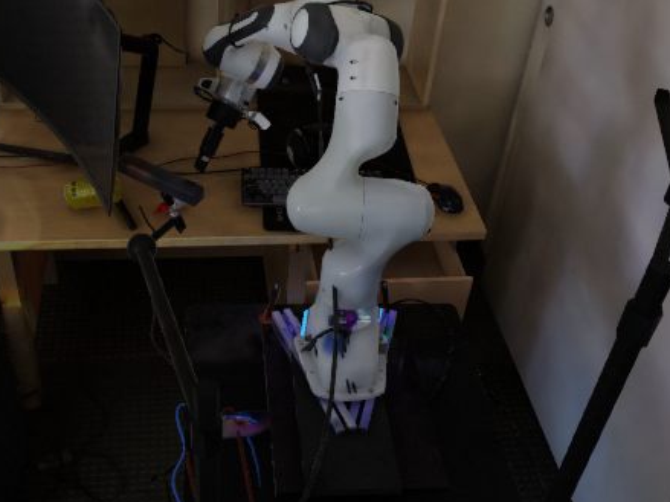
> what is distance of the black headphones @ (302,138) to the camera
about 2.17m
> what is distance of the black computer mouse @ (455,205) to the camera
about 2.14m
> what is distance of the black desktop monitor @ (40,60) to the camera
about 1.99m
> what is distance of point (249,472) to the camera
about 1.52m
> what is distance of point (589,290) to the camera
about 2.30m
> what is distance of point (475,95) to the camera
about 2.88m
> Distance, the black computer mouse @ (455,205) to the black desktop monitor @ (40,60)?
about 1.05m
> Depth to point (241,299), please.
about 2.94m
